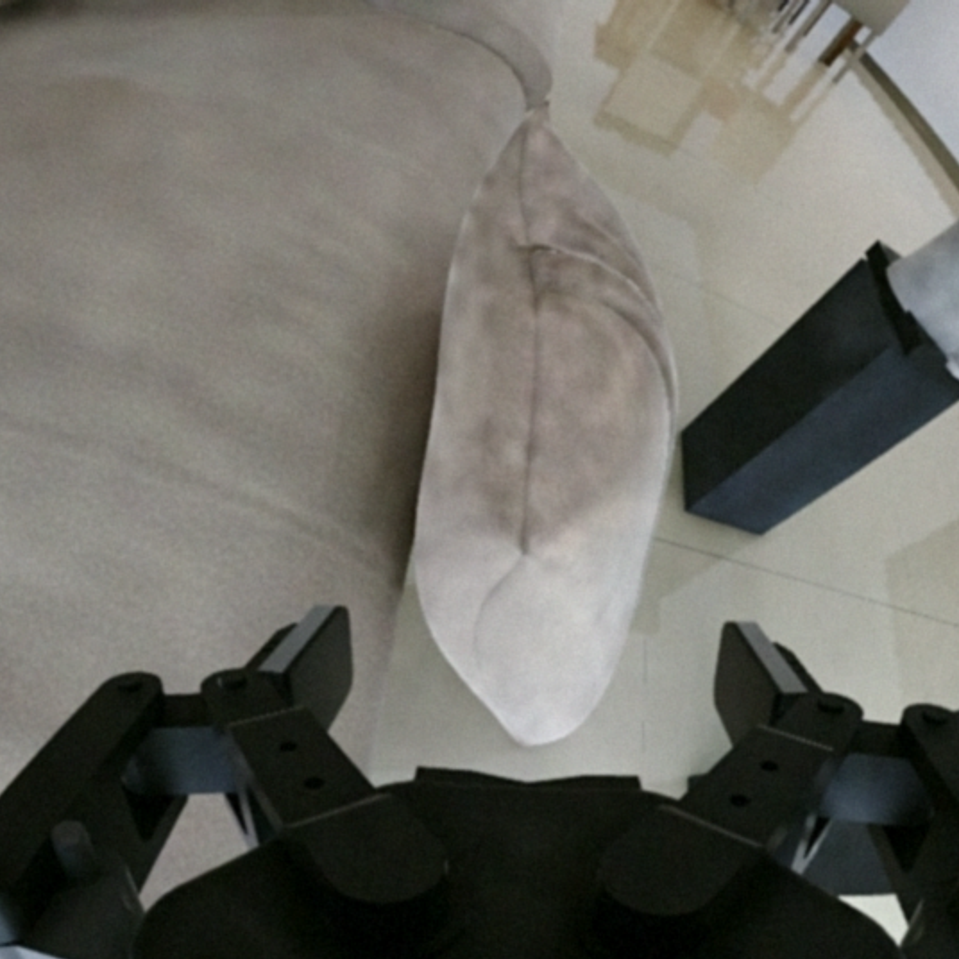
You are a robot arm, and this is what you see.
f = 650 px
How should the TCP move vertically in its camera image, up or down, to point straight at pixel column 104, row 156? Answer in a sentence.
=> In image space, the end effector points at pixel column 104, row 156 after moving up.
Please give the horizontal and the vertical move that line up the jaws with the beige pillow at column 503, row 501. Answer in a sentence.
=> In the plane normal to the approach direction, the tool must move to align with the beige pillow at column 503, row 501 by 1.0 centimeters to the left and 2.4 centimeters up.
From the wrist camera view, how far is pixel column 390, row 111 from the fingertips? Answer in a sentence.
=> From the end effector fingertips to pixel column 390, row 111 it is 44.7 centimeters.
how far sideways is pixel column 140, row 607 from the tool tip
Answer in a sentence.
=> The horizontal offset in the image from the tool tip to pixel column 140, row 607 is 15.5 centimeters to the left.
What left-right shift would put the TCP in line with pixel column 104, row 156? Answer in a sentence.
=> Taken left-right from the claw, pixel column 104, row 156 is located 26.4 centimeters to the left.
How far must you still advance to be level with the beige pillow at column 503, row 501? Answer in a sentence.
=> Along where the gripper points, the separation between its tips and the beige pillow at column 503, row 501 is 4.8 centimeters.
